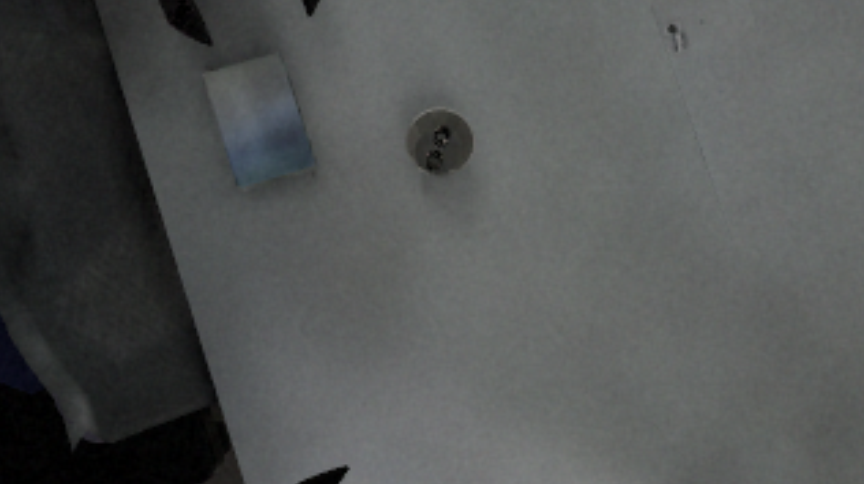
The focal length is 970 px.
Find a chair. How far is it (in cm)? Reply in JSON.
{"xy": [4, 198], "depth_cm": 83.6}
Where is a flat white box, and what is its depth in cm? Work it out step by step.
Location: (263, 108)
Endpoints: (241, 63), (278, 179)
Size in the image = √((278 − 241)² + (179 − 63)²) = 122 px
Physical size ≈ 12.4 cm
Depth = focal length × physical size / size in the image = 970 × 12.4 / 122 = 98.6 cm
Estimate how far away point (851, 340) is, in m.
1.077
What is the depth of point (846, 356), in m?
1.074
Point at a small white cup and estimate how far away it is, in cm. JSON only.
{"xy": [425, 132], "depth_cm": 103.0}
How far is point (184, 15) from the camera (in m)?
0.904
